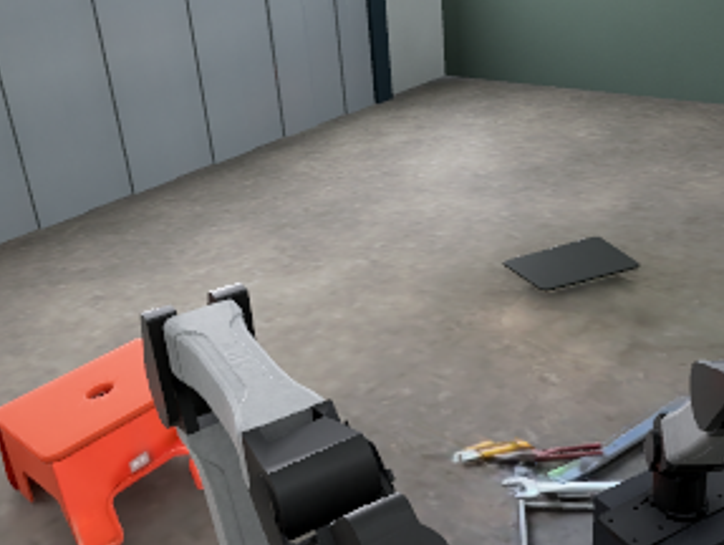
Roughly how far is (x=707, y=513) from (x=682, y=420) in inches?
7.85

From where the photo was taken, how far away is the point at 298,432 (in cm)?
54.7

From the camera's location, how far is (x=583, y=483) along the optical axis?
1316 millimetres

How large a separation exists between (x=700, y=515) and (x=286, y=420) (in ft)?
2.317

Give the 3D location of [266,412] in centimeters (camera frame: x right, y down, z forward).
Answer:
(-6.4, 9.3, 56.4)

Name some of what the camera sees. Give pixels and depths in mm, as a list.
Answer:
- red handled cutters [525,457]: 1365 mm
- orange plastic stool [81,455]: 1224 mm

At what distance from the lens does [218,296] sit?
71.0 cm

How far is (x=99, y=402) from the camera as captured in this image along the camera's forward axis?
1307mm

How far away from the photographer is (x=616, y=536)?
1.041m

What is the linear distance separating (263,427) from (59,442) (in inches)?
30.69

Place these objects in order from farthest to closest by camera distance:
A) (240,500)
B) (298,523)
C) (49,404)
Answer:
1. (49,404)
2. (240,500)
3. (298,523)

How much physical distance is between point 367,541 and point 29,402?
1029mm

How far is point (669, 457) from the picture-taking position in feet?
3.178

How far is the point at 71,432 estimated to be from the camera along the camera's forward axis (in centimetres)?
124.0

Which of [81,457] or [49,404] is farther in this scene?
[49,404]

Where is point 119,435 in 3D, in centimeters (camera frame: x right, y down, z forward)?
(-36.5, 24.5, 126.4)

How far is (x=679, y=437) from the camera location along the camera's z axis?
94.4 cm

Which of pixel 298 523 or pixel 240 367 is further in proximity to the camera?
pixel 240 367
